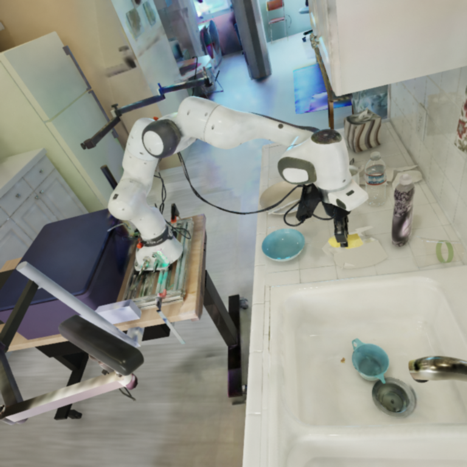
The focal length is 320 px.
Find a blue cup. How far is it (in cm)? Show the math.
Location: (365, 356)
Endpoints: (365, 378), (372, 343)
Size in the image = sqrt((372 - 365)^2 + (378 - 343)^2) = 36 px
Physical size ≈ 10.0 cm
Depth = focal length * physical size / size in the image = 320 * 10.0 / 36 = 88.9 cm
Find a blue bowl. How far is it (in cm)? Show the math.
Location: (278, 239)
Endpoints: (262, 245), (304, 245)
Size in the image = 304 - 262 = 42 px
Physical size ≈ 14.3 cm
Depth = focal length * physical size / size in the image = 320 * 14.3 / 42 = 109.0 cm
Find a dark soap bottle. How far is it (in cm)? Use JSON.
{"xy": [405, 208], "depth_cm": 89.8}
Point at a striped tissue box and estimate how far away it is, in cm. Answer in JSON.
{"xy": [355, 135], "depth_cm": 136.6}
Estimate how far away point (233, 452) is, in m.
1.532
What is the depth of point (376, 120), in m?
1.337
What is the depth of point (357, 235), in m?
0.965
